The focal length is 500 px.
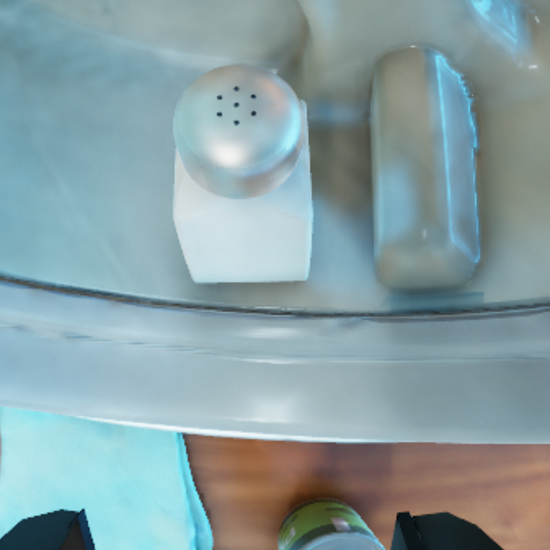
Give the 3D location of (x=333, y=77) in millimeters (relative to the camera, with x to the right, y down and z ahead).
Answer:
(19, -62, 149)

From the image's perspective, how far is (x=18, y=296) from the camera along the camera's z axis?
0.14 metres

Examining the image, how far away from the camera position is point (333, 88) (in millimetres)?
156

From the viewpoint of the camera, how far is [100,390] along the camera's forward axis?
0.16 m

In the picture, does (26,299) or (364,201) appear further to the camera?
(364,201)

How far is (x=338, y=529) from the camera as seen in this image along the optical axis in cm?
18.7

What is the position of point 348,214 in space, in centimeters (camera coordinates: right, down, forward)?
(2.4, -1.9, 15.8)

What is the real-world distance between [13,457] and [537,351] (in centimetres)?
24.4

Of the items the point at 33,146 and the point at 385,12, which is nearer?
the point at 385,12

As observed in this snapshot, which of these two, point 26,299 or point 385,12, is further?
point 26,299

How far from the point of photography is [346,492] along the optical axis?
0.797ft

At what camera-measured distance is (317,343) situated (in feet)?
0.50

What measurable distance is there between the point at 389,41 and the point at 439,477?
0.715 feet

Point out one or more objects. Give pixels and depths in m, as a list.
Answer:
- white shaker (235,147): 0.082 m
- green can (310,537): 0.186 m

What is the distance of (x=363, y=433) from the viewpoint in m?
0.16

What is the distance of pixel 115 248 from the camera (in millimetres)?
151

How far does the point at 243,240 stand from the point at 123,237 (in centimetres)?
5.6

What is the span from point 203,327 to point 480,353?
8.3cm
